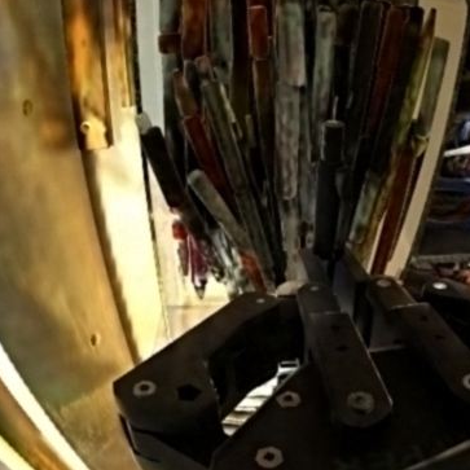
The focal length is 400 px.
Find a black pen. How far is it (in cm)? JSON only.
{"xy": [333, 200], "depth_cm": 13.9}
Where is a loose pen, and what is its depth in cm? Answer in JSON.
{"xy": [284, 153], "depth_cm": 18.8}
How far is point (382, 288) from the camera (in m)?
0.120
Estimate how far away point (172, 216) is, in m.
0.218
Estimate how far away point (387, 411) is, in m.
0.065
